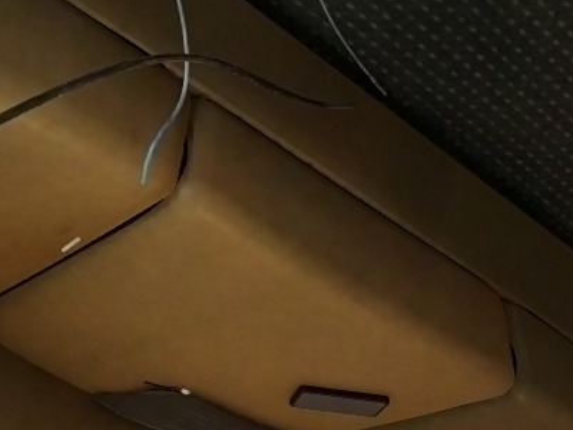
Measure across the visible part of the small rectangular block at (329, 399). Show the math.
Real size ≈ 12.5 cm
Opposite edges: (292, 395), (385, 407)
Apparent size = sqrt((385 - 292)^2 + (407 - 395)^2) = 94 px
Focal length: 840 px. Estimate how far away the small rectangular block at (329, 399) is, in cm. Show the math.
Depth = focal length * real size / apparent size = 840 * 12.5 / 94 = 111.7 cm
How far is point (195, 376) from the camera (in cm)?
111.7
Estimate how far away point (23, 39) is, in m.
0.79
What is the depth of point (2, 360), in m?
1.16
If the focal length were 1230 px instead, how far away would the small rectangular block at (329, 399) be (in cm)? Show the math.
Depth = focal length * real size / apparent size = 1230 * 12.5 / 94 = 163.6 cm
